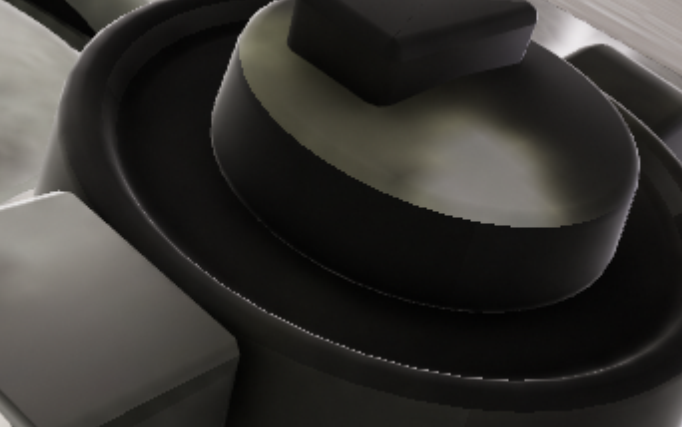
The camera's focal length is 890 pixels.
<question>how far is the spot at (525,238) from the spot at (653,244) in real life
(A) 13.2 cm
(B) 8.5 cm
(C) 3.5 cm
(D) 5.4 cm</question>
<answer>C</answer>
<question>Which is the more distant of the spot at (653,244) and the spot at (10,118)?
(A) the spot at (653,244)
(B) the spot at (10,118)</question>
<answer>B</answer>
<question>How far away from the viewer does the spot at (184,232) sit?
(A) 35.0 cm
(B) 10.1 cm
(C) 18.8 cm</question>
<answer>B</answer>
